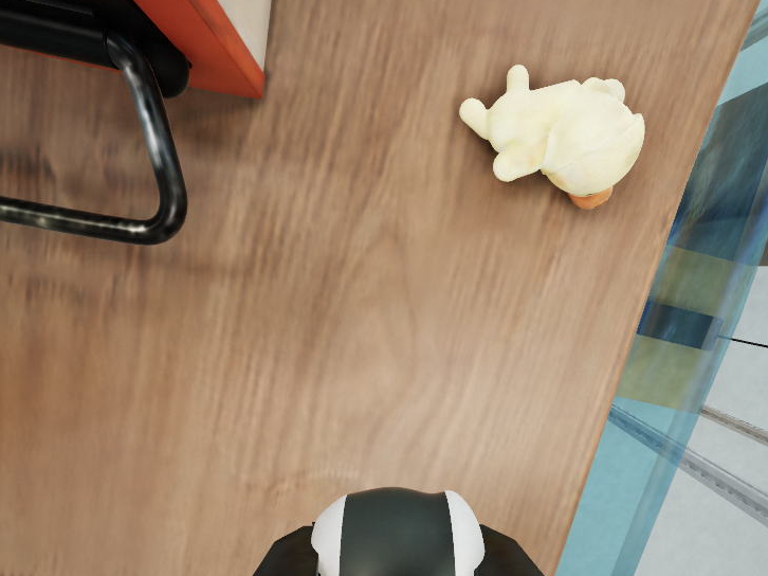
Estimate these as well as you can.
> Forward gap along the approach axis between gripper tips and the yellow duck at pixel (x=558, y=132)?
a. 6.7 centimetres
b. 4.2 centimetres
a.
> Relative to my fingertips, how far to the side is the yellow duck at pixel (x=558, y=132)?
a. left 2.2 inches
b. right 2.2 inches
b.
